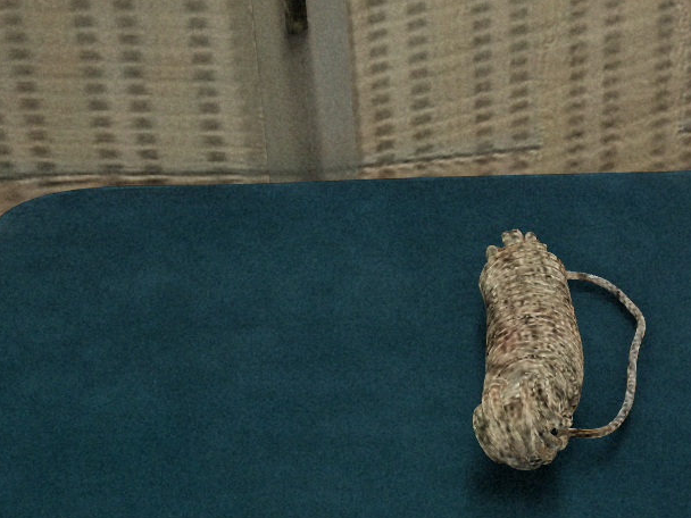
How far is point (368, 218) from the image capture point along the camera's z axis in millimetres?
897

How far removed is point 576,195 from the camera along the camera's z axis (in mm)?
900

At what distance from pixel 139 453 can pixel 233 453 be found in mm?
44

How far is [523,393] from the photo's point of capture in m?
0.687

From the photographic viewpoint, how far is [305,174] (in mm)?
956

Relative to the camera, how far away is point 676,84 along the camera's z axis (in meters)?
1.044

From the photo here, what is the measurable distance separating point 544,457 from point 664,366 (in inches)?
4.51

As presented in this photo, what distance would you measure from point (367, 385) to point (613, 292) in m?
0.136

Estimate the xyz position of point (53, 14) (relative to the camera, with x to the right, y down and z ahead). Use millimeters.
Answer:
(-162, -137, 926)

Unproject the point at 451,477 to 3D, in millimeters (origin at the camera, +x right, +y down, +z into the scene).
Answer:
(48, 98, 730)

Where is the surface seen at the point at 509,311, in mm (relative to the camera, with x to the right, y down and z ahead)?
(76, 24, 752)

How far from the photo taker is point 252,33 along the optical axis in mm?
911

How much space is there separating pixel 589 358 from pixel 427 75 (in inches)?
9.50

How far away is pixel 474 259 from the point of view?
85.9 centimetres

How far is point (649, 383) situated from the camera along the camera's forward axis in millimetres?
770

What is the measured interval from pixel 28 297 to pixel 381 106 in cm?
23.4

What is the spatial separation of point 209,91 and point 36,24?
102mm

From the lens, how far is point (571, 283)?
837mm
